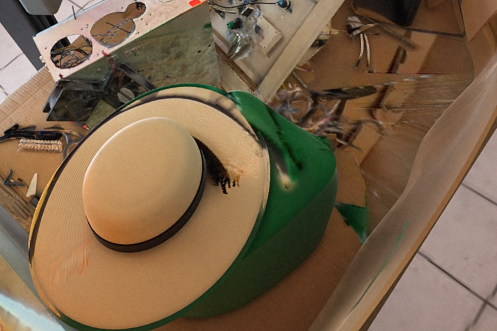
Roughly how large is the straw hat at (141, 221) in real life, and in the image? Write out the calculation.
Physical span ~ 35.1 cm
Endpoints: (51, 312), (245, 118)
Apparent span = sqrt((245 - 51)**2 + (312 - 118)**2) = 274 px
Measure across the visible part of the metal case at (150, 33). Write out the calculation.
Physical span ~ 31.9 cm
Endpoints: (39, 51), (211, 24)
Apparent span = sqrt((211 - 39)**2 + (51 - 24)**2) = 174 px
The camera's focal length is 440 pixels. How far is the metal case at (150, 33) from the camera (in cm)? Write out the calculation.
Distance = focal length * physical span / apparent span = 440 * 31.9 / 174 = 80.7 cm
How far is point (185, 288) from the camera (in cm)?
52.0
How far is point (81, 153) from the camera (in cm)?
64.9
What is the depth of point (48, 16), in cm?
134.8
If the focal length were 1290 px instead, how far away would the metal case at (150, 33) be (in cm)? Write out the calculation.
Distance = focal length * physical span / apparent span = 1290 * 31.9 / 174 = 236.5 cm
